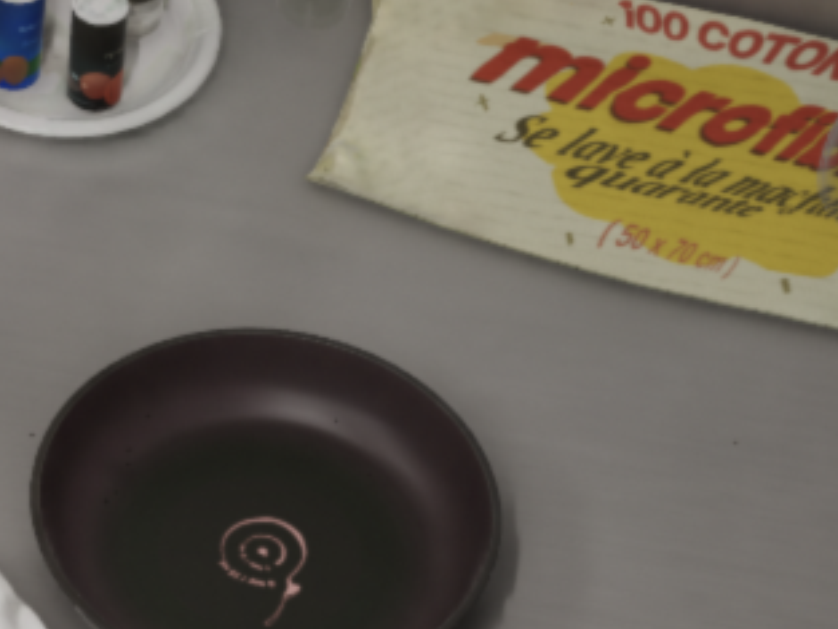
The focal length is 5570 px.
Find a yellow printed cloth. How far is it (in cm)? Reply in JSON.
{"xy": [643, 140], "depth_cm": 400.7}
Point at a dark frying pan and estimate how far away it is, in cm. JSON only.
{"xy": [247, 456], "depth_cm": 378.8}
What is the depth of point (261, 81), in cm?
404.1
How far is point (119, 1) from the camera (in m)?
3.963
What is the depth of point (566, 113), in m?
4.023
